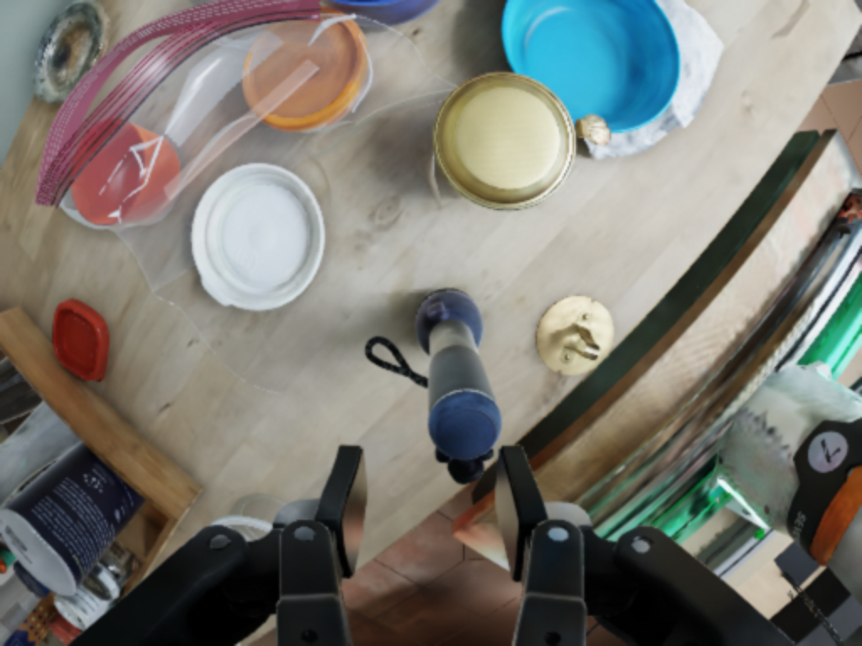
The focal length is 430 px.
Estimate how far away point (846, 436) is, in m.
0.212
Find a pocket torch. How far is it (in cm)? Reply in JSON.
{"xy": [453, 399], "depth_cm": 14.6}
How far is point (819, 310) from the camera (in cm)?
30.3
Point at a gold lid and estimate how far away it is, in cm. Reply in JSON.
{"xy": [568, 335], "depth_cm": 29.3}
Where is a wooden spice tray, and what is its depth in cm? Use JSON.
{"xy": [128, 453], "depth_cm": 29.5}
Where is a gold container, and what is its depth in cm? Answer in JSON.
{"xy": [499, 118], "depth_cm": 19.4}
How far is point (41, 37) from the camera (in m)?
0.203
